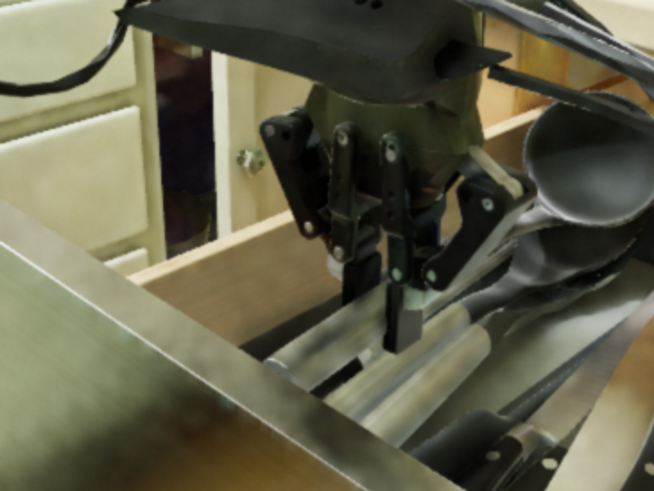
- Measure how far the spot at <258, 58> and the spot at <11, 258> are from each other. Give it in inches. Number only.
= 5.1
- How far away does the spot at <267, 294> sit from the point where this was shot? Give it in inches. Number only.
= 22.4
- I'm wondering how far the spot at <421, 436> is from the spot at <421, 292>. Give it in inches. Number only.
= 4.3
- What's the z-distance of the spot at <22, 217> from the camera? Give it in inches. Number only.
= 16.8
